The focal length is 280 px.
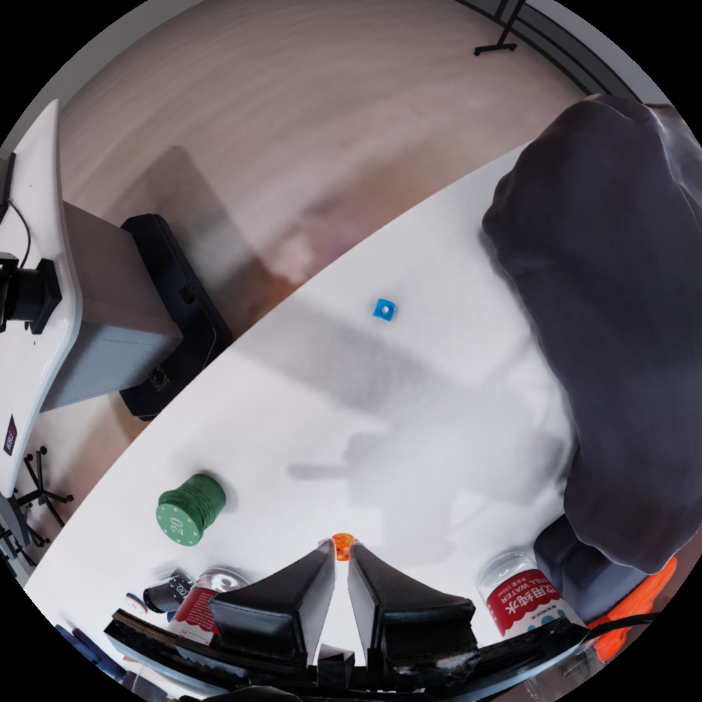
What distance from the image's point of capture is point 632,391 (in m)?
0.10

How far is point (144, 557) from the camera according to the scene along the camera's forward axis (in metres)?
0.20

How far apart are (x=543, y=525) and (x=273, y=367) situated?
30.1 cm

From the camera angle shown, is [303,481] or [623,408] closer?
[623,408]

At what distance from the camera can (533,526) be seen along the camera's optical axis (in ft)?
0.65

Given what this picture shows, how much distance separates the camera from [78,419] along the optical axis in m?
0.95

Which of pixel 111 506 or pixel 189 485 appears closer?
pixel 189 485

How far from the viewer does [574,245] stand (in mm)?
86

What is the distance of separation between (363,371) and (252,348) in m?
0.08

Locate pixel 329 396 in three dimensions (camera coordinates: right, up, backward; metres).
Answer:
(-0.015, -0.032, -0.194)

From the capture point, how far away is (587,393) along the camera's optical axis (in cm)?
13.5

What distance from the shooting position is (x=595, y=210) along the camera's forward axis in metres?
0.07

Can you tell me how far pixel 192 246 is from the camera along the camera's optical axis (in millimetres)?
929

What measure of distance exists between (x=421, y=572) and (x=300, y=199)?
108.7cm

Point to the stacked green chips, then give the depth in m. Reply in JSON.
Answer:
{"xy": [171, 512], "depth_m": 0.145}

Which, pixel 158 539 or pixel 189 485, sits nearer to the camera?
pixel 189 485

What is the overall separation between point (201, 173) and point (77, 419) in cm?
139.9

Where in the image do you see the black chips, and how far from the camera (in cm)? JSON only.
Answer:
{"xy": [164, 601], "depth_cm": 16.1}

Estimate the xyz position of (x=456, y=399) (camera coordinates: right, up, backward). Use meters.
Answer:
(0.078, -0.036, -0.194)
